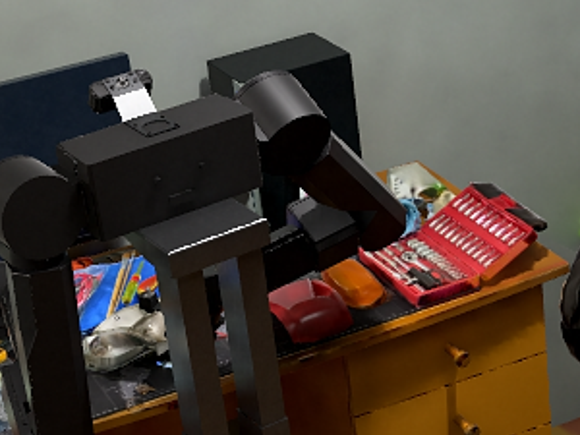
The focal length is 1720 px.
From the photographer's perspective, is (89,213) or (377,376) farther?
(377,376)

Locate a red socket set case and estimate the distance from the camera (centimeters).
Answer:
(416, 296), 302.9 centimeters

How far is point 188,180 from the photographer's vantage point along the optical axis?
95.11 inches

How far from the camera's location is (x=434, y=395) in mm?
3137

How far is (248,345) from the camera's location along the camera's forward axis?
2.453 meters

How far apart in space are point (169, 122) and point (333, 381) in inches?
33.61

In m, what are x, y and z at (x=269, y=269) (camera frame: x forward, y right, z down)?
(2.760, -0.033, 0.084)

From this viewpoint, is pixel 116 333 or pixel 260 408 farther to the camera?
pixel 116 333

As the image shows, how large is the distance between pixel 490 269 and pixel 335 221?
413mm

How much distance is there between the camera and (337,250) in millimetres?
2787

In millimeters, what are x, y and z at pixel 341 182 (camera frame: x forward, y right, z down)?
(2652, 79, -54)

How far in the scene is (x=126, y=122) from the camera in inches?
96.31

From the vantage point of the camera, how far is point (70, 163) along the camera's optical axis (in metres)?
2.375

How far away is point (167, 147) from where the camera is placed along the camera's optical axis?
238.2 centimetres

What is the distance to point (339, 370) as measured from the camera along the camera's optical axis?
3.075 m

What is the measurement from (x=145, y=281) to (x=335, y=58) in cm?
55.9

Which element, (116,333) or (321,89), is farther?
(321,89)

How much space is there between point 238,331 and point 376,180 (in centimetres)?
40.8
